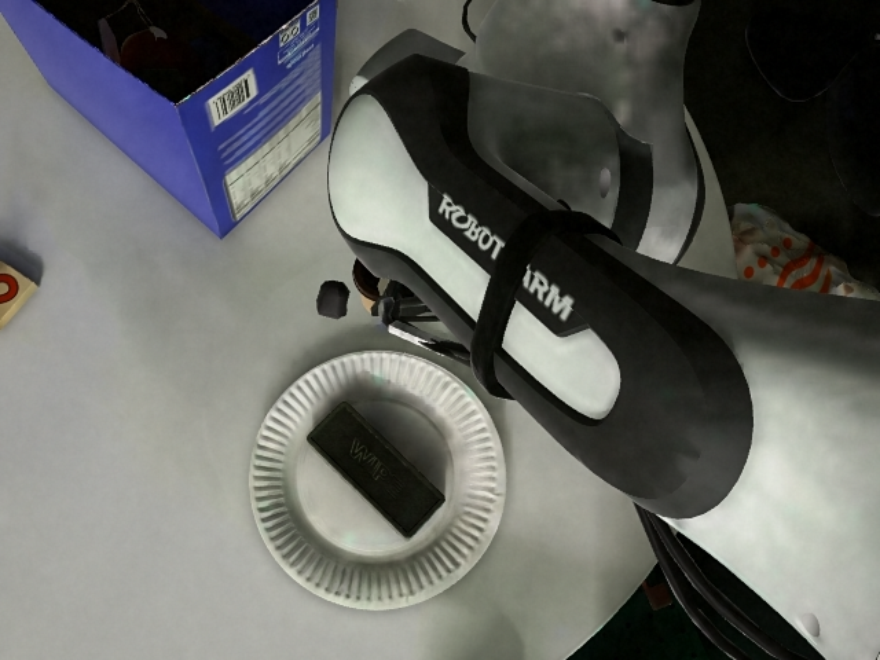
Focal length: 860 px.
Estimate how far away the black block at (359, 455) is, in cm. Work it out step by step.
True span ≈ 12.6 cm
Opposite edges: (323, 419), (427, 521)
Span in the image = √((427 - 323)² + (521 - 419)²) = 146 px
Distance from the camera = focal length × true span / span in the image = 860 × 12.6 / 146 = 74.2 cm
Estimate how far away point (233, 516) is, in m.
0.748
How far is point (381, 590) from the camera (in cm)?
72.8
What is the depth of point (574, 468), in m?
0.789
